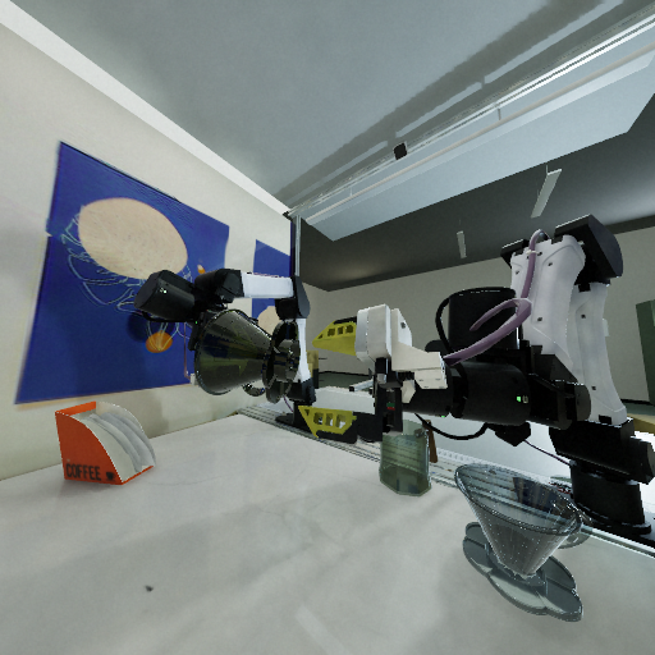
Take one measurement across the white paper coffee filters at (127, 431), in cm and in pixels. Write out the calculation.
Real size ≈ 13.5 cm
Edge pixels: (113, 413), (155, 464)
Size in pixels = sqrt((155 - 113)^2 + (464 - 413)^2) = 66 px
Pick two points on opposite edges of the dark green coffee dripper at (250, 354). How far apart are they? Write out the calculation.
Real size ≈ 11.4 cm
Edge pixels: (195, 347), (299, 362)
Size in pixels = sqrt((299 - 195)^2 + (362 - 347)^2) = 105 px
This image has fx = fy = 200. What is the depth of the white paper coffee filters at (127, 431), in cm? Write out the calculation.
Distance from the camera = focal length * real size / size in pixels = 200 * 13.5 / 66 = 40.9 cm
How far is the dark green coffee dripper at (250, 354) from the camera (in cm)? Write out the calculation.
Distance from the camera = focal length * real size / size in pixels = 200 * 11.4 / 105 = 21.7 cm
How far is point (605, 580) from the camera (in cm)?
21.8
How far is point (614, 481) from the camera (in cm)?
27.8
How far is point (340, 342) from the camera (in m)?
0.236
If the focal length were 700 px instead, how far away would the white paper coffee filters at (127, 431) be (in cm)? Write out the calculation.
Distance from the camera = focal length * real size / size in pixels = 700 * 13.5 / 66 = 143.2 cm
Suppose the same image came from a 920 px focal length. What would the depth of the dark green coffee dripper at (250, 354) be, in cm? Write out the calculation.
Distance from the camera = focal length * real size / size in pixels = 920 * 11.4 / 105 = 99.9 cm
